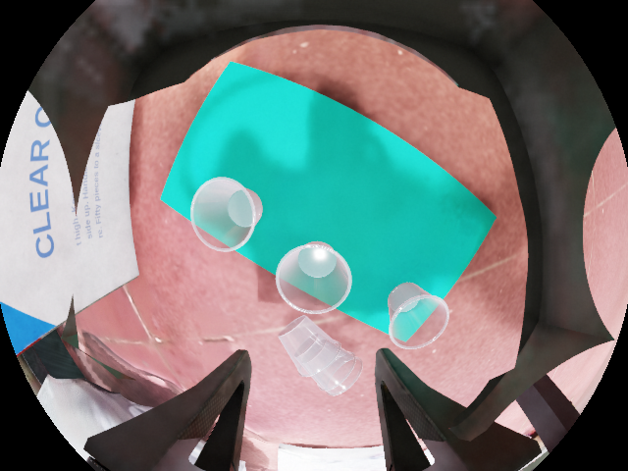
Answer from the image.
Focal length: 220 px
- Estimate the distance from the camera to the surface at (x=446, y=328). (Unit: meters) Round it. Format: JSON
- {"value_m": 0.16}
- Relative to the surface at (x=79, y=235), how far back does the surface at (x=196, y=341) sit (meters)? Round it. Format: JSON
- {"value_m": 0.08}
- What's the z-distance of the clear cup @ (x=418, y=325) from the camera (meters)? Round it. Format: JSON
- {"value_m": 0.14}
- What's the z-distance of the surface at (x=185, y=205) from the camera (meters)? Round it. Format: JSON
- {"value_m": 0.15}
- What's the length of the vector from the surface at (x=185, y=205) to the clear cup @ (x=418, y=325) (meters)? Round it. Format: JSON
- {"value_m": 0.19}
